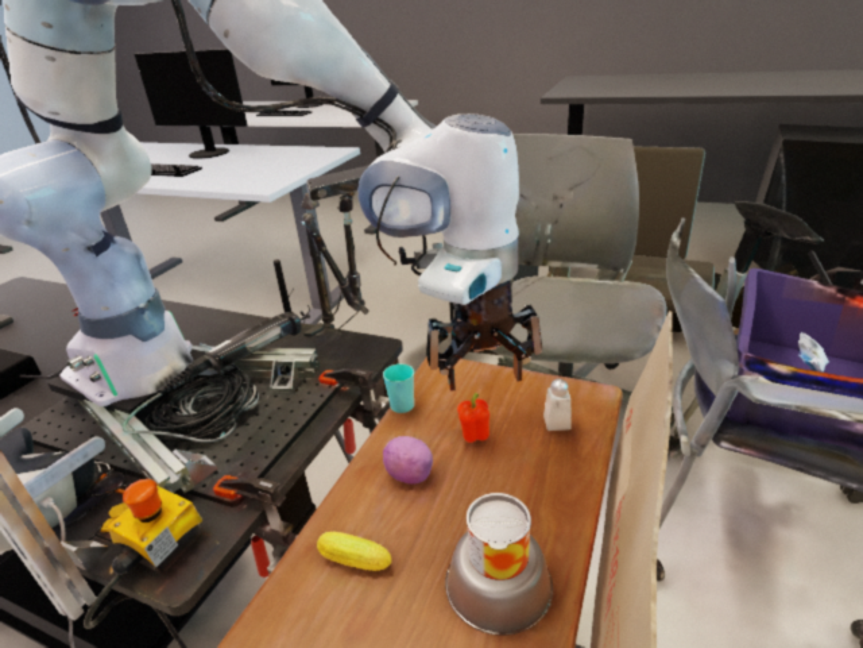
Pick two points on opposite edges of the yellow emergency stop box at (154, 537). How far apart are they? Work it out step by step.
True span ≈ 9.0 cm
Opposite edges: (117, 517), (183, 554)
Span in pixels = √((183 − 117)² + (554 − 517)²) = 76 px
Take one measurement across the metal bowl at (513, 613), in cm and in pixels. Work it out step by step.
True span ≈ 11.7 cm
Opposite edges: (445, 582), (552, 586)
Span in pixels = √((552 − 445)² + (586 − 582)²) = 107 px
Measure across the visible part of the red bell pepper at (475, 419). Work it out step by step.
True span ≈ 6.2 cm
Opposite edges: (471, 399), (479, 439)
Span in pixels = √((479 − 471)² + (439 − 399)²) = 41 px
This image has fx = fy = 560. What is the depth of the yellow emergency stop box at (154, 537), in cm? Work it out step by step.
Depth = focal length × true span / span in pixels = 560 × 9.0 / 76 = 66.3 cm
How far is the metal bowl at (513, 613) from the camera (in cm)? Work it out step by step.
Depth = focal length × true span / span in pixels = 560 × 11.7 / 107 = 61.2 cm
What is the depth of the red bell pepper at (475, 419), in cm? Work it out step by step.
Depth = focal length × true span / span in pixels = 560 × 6.2 / 41 = 84.7 cm
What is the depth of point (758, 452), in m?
1.147
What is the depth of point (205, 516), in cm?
74.6
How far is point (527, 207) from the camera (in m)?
1.794
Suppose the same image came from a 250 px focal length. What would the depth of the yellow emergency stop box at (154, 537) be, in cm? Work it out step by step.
Depth = focal length × true span / span in pixels = 250 × 9.0 / 76 = 29.6 cm
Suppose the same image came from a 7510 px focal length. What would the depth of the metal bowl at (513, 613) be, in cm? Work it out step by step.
Depth = focal length × true span / span in pixels = 7510 × 11.7 / 107 = 821.2 cm
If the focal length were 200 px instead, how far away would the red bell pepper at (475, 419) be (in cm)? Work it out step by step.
Depth = focal length × true span / span in pixels = 200 × 6.2 / 41 = 30.2 cm
